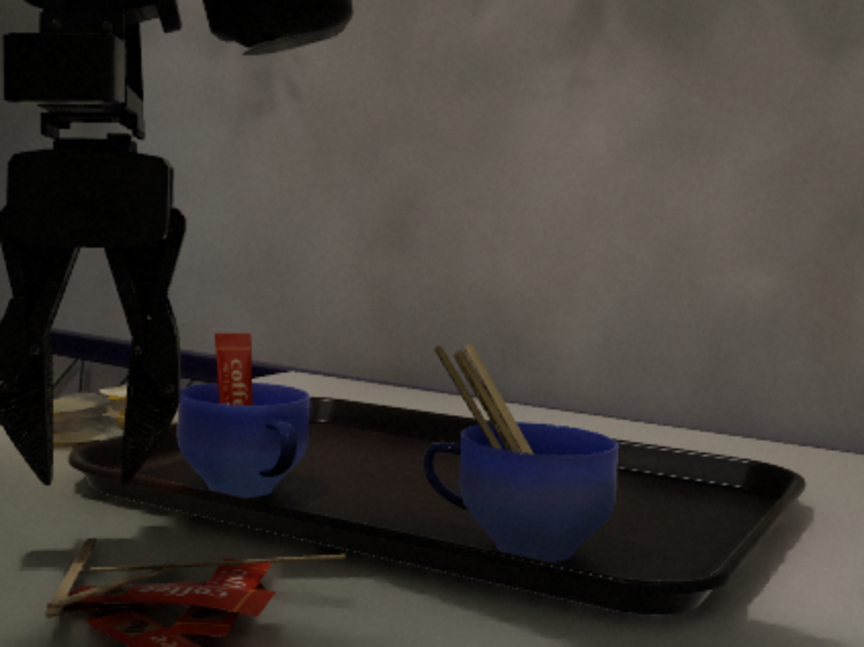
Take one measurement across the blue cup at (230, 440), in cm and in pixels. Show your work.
True size ≈ 8.2 cm
Opposite edges: (178, 440), (308, 440)
Size in pixels = 308 − 178 = 130 px
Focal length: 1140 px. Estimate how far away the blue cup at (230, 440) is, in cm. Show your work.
Distance = focal length × true size / size in pixels = 1140 × 8.2 / 130 = 71.9 cm
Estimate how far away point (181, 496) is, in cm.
68.1
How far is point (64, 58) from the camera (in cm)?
46.5
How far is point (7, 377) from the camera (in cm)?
57.8
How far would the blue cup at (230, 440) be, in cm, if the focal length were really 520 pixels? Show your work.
Distance = focal length × true size / size in pixels = 520 × 8.2 / 130 = 32.8 cm
